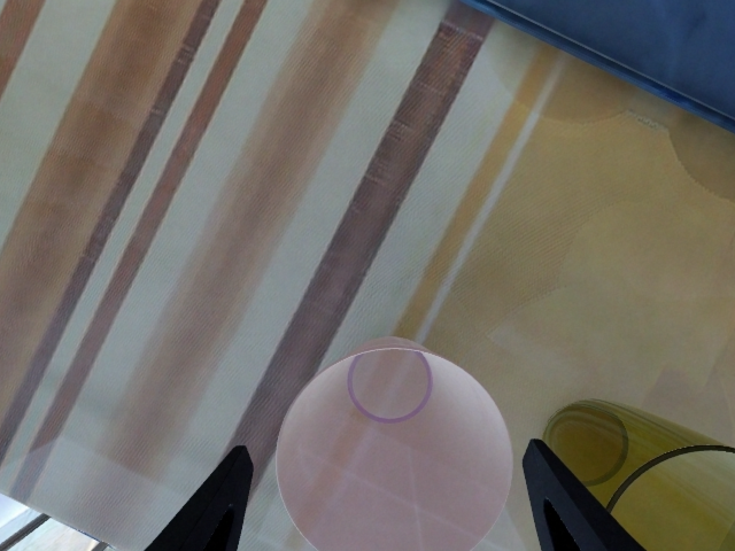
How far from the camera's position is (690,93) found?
0.537ft

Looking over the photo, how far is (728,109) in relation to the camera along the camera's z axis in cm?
16.3

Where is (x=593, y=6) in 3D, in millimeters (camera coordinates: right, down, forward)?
(114, -135, 165)

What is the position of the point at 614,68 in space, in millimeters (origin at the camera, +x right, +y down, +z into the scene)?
(117, -97, 154)

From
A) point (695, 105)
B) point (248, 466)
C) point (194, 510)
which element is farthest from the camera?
point (695, 105)

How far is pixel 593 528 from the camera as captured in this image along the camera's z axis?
7.3 centimetres

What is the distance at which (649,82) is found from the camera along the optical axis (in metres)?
0.153

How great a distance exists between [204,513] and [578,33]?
24.6cm

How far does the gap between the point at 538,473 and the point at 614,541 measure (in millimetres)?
28

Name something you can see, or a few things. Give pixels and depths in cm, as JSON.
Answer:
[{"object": "pink plastic cup", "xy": [409, 488], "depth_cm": 13.8}]

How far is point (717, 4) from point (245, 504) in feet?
0.995

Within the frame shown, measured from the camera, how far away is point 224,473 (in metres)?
0.096

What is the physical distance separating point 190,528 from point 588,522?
91 mm

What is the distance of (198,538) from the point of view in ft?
0.271

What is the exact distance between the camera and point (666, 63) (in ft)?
0.538

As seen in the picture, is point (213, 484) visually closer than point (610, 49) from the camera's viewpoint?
Yes

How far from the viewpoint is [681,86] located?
0.164m

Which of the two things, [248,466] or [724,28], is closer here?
[248,466]
